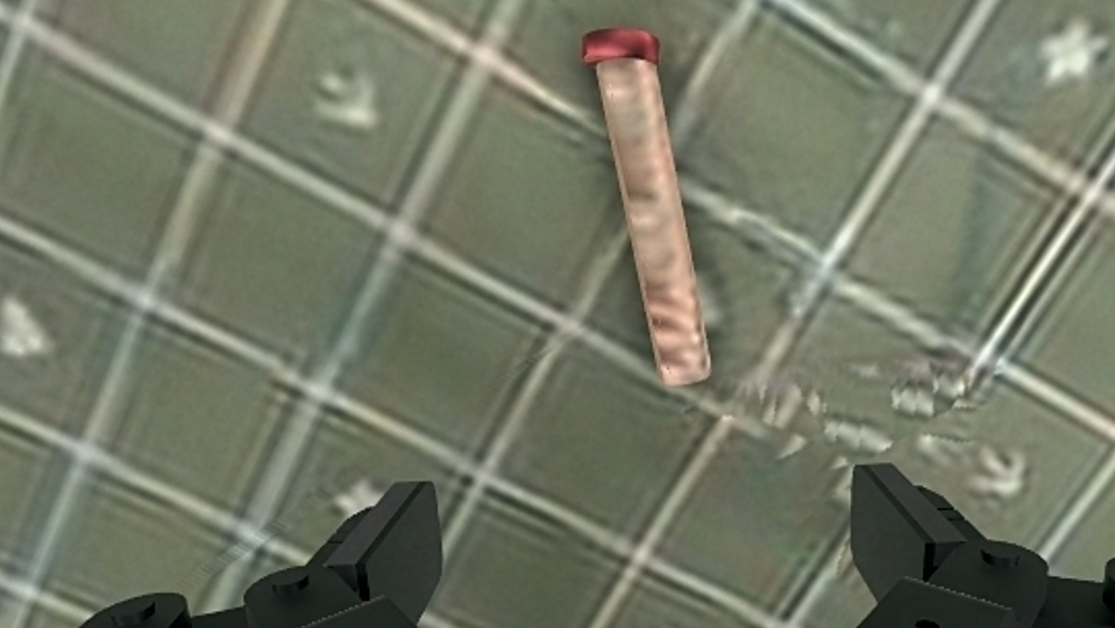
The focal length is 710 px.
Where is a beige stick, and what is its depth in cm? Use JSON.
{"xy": [628, 102], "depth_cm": 16.1}
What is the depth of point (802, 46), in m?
0.173
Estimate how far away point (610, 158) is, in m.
0.179
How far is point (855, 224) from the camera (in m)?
0.183
